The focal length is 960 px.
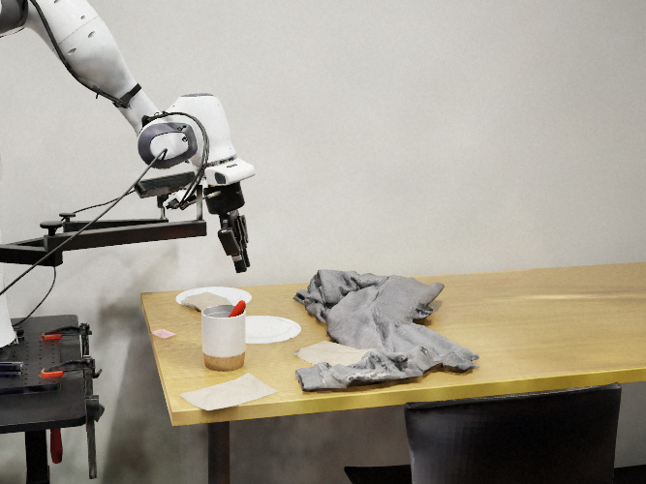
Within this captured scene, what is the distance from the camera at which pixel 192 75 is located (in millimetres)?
2388

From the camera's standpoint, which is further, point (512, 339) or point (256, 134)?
point (256, 134)

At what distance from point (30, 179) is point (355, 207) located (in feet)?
2.770

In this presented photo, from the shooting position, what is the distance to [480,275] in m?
2.639

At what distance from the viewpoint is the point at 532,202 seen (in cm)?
272.3

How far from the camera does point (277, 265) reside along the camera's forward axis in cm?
256.2

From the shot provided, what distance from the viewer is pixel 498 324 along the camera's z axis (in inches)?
87.80

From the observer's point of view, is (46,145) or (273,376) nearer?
(273,376)

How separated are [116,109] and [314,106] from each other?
1.659 ft

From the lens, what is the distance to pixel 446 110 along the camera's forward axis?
8.500ft

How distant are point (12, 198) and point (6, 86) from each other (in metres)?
0.273

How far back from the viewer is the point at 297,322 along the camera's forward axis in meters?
2.224

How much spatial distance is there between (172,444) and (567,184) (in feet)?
4.337

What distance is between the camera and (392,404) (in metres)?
1.845

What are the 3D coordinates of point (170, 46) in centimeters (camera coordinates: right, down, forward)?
(-37.6, -48.3, 235.9)

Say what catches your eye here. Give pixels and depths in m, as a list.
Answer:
- white mug (230,335): 1.902 m
- large white plate (272,330): 2.135 m
- chair (542,450): 1.825 m
- grey cloth garment (343,298): 2.218 m
- beige napkin (248,388): 1.832 m

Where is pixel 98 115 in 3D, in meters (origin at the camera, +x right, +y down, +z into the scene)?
(-0.554, -0.311, 2.350)
